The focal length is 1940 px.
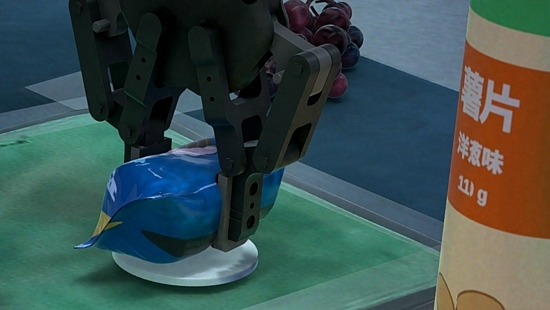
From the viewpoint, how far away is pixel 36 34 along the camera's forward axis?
1236 millimetres

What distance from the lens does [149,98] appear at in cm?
87.3

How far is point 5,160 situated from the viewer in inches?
39.81

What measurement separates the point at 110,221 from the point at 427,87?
1.279 ft

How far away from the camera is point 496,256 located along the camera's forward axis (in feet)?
2.236

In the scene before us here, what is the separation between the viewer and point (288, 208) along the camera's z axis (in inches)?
38.47

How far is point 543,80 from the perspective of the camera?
0.656 metres

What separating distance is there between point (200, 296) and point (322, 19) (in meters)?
0.382

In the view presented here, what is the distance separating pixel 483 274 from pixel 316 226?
27.5 centimetres

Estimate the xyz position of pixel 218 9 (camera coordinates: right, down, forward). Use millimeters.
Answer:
(-24, -63, 840)

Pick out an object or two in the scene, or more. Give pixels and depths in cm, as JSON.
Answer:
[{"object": "blue packet", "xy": [180, 192], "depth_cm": 84.5}]

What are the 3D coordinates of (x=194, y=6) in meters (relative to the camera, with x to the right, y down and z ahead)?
(-0.035, -0.065, 0.847)

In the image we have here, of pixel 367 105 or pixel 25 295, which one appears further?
pixel 367 105

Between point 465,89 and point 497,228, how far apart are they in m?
0.050

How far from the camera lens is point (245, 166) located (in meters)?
0.856

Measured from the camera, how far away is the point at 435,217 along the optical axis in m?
0.991

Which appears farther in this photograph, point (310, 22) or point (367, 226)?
point (310, 22)
